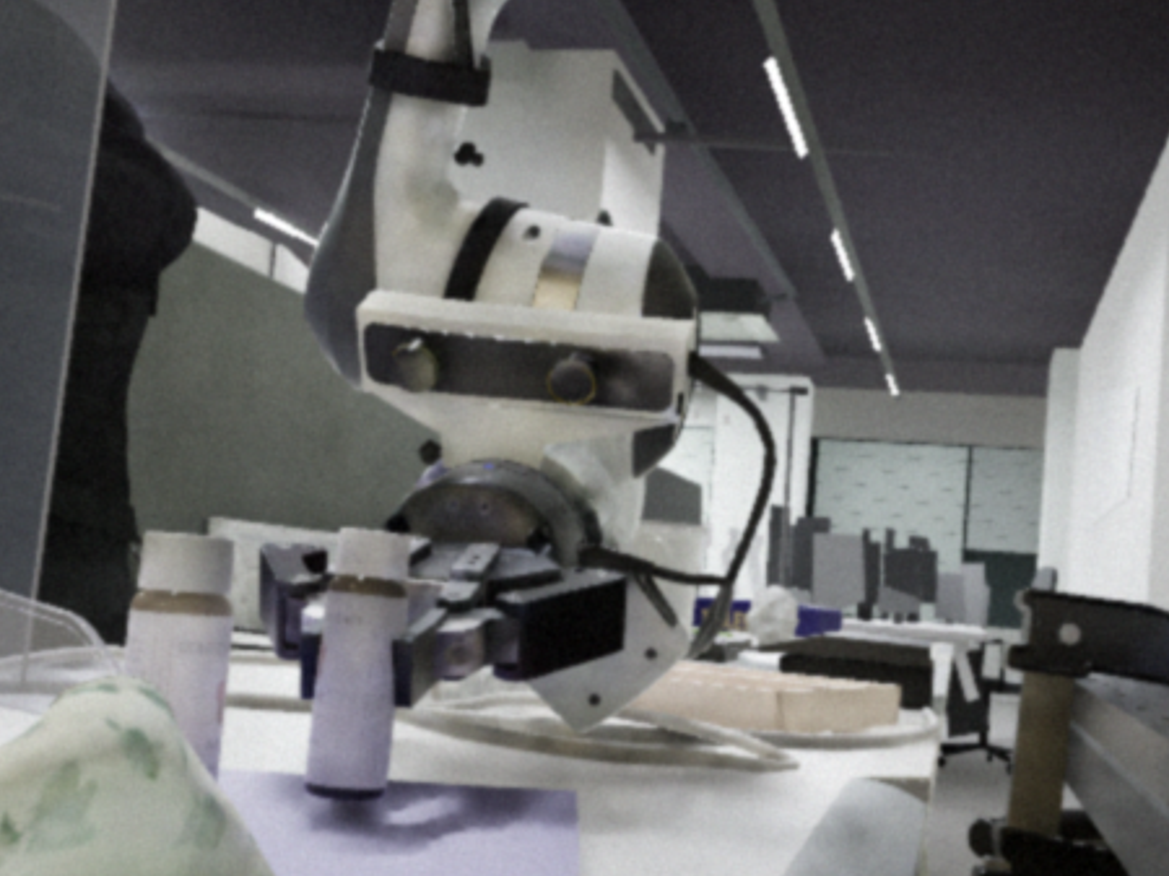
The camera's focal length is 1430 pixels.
Q: How long is it, the small bottle located at (341,700)? Measure in meters. Just the number.
A: 0.077
Q: Which is the far one, the small bottle located at (341,700) or the dark flat box located at (809,645)?
A: dark flat box
Q: how wide the small bottle located at (341,700) is? Measure in meters. Just the number.
A: 0.021
